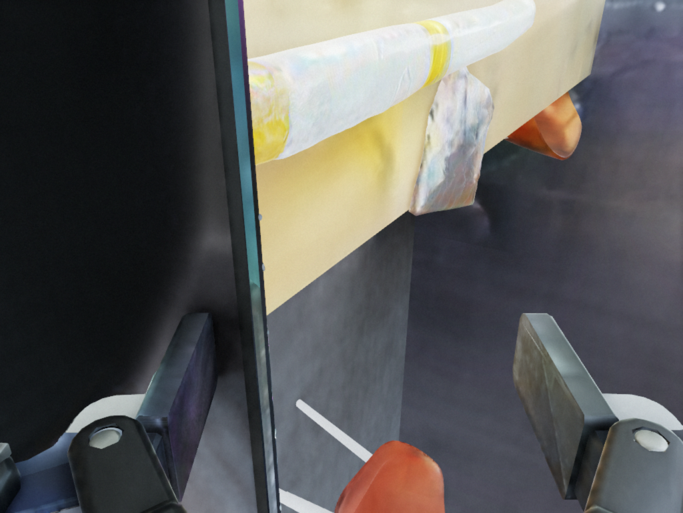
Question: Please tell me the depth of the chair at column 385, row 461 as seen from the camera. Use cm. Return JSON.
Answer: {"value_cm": 198.2}

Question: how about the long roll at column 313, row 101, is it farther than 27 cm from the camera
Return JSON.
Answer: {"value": true}

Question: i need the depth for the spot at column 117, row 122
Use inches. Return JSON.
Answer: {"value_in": 4.6}

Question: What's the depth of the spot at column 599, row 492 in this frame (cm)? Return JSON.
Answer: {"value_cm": 7.7}

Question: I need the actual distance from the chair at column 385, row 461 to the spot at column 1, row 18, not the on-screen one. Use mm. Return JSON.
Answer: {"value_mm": 2046}

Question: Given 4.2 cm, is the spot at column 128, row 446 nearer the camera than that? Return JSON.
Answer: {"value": false}

